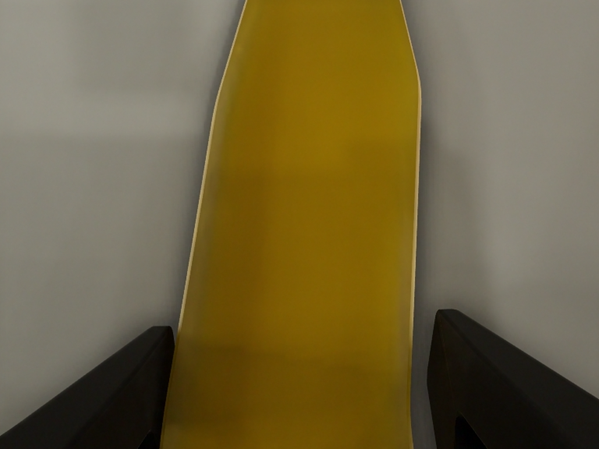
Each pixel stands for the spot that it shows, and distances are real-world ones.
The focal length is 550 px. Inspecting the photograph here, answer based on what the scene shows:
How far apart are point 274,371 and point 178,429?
1.4 centimetres

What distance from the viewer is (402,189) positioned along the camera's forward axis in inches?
3.17

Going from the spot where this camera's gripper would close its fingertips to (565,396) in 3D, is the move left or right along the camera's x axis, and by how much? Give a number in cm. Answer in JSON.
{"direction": "right", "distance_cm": 2.3}

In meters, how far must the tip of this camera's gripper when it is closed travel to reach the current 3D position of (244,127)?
0.035

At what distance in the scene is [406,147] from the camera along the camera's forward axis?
83 millimetres

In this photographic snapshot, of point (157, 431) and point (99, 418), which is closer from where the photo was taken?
point (99, 418)

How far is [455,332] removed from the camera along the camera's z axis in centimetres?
7.0

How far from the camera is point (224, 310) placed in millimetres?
75

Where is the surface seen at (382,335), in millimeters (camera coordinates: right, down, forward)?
(11, 15, 74)

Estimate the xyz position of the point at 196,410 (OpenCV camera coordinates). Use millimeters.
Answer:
(-13, 24, 71)

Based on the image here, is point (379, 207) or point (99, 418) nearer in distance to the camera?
point (99, 418)

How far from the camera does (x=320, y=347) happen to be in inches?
2.91

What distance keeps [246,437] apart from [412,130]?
0.050m

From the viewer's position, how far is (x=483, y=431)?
6.0 cm

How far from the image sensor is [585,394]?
0.050m

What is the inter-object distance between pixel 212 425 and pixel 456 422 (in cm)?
3.1

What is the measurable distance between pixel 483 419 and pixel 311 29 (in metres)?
0.062

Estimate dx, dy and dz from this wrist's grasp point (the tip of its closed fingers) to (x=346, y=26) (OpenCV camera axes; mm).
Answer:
(7, -51, 5)

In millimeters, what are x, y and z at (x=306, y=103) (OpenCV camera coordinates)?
(1, -19, 85)

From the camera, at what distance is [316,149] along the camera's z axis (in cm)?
8.2

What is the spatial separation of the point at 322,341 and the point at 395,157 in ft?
0.095

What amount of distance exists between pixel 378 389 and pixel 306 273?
18mm

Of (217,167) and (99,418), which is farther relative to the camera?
(217,167)

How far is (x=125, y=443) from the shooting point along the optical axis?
0.060 meters
